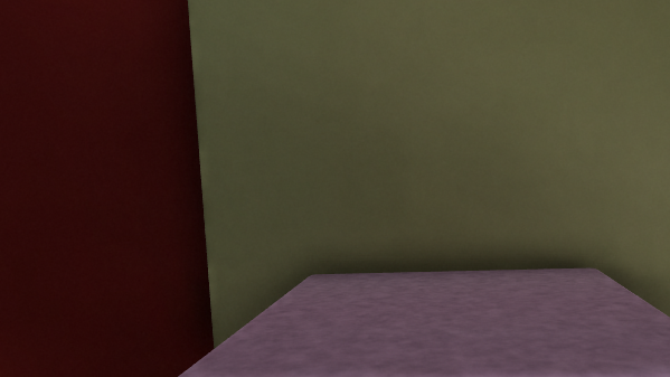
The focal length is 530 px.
In this image, the depth of the spot at pixel (140,311) is roughly 14.2cm.
distance from the spot at pixel (3,281) to the spot at pixel (380,167) is roughly 10.4cm
The spot at pixel (3,281) sits 14.9cm from the camera.
Of the two, the spot at pixel (101,57) and the spot at pixel (380,167), the one nearest the camera is the spot at pixel (380,167).
distance from the spot at pixel (328,293) to the spot at pixel (140,311) is roughly 7.1cm
